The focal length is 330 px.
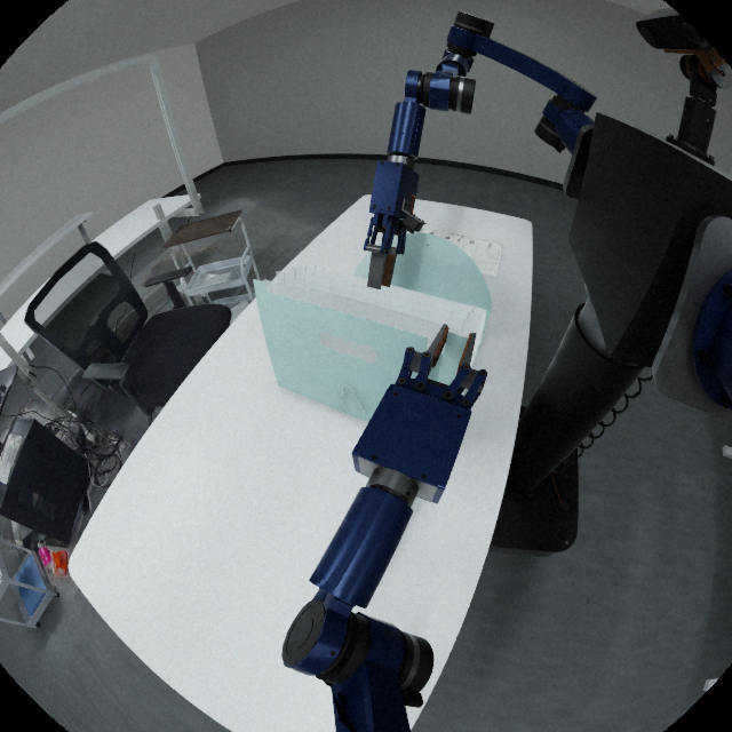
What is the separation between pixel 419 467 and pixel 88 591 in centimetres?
70.3

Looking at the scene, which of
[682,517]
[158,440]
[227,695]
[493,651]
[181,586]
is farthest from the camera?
[682,517]

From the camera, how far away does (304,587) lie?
0.41 meters

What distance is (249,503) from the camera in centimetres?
49.6

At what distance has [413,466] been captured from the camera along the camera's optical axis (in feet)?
0.82

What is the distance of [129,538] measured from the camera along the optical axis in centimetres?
44.5

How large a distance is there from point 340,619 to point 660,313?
1.318 feet

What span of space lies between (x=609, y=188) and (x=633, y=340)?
20.9 centimetres

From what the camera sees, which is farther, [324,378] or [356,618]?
[324,378]

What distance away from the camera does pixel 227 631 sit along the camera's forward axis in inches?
13.88

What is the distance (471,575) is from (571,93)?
91.1 centimetres

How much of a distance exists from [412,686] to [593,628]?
131.4 centimetres

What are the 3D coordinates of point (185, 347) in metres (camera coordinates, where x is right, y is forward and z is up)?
(-0.697, 1.125, 0.073)

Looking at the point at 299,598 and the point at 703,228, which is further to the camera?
the point at 299,598

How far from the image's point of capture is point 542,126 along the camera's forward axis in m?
0.51

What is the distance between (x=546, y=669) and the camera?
693 millimetres

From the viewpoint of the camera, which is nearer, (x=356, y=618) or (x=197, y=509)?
(x=356, y=618)

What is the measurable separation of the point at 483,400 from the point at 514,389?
0.07m

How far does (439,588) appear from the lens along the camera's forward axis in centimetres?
39.1

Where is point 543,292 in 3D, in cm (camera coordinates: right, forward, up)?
(123.2, 198.3, 51.1)

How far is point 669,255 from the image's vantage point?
192 millimetres

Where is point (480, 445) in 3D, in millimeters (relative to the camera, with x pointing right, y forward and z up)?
(201, 534, -139)

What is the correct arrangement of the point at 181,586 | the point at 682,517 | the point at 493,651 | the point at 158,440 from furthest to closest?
the point at 682,517 > the point at 493,651 > the point at 158,440 > the point at 181,586
